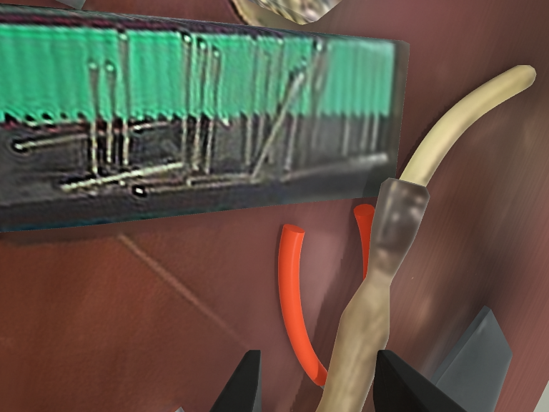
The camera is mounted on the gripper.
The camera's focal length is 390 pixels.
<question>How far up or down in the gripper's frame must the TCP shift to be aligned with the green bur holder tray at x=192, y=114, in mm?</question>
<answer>up by 50 millimetres</answer>
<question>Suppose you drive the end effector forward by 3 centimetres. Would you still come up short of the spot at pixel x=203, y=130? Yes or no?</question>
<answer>yes</answer>
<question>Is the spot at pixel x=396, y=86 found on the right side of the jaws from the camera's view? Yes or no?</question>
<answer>yes</answer>
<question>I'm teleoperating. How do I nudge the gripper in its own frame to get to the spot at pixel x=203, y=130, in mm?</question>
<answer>left by 34 millimetres; up by 44 millimetres; forward by 63 millimetres</answer>
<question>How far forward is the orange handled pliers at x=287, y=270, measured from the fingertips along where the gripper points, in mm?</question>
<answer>around 68 millimetres</answer>
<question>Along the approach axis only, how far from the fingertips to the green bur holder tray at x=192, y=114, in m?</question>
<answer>around 0.06 metres</answer>
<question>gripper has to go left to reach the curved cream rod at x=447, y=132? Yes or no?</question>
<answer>no</answer>
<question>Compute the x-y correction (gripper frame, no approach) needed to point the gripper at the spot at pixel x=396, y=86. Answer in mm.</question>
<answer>right by 39 millimetres; up by 56 millimetres</answer>
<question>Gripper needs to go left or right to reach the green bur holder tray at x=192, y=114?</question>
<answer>left</answer>
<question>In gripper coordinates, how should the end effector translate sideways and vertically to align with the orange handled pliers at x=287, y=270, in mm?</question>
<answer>left by 5 millimetres; down by 13 millimetres</answer>
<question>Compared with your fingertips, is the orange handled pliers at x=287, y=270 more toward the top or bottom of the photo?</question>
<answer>top</answer>
